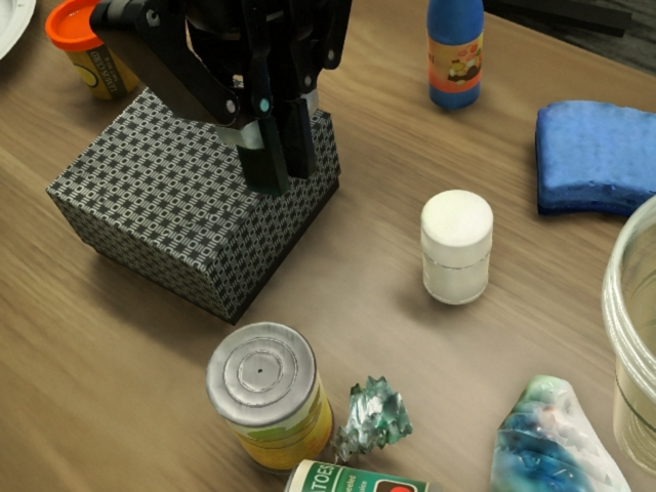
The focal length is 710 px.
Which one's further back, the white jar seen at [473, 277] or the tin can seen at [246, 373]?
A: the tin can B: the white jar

B

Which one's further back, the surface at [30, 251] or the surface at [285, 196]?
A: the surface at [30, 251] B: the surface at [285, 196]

A

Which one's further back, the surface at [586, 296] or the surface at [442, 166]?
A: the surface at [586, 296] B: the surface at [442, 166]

B

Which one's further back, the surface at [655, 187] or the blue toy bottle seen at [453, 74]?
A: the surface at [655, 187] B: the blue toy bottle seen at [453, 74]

B

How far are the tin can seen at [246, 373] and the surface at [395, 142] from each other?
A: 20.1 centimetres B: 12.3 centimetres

A

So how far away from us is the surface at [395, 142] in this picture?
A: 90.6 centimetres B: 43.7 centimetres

B

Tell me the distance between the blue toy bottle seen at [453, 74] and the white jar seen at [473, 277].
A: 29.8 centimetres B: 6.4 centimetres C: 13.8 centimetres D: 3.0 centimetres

C

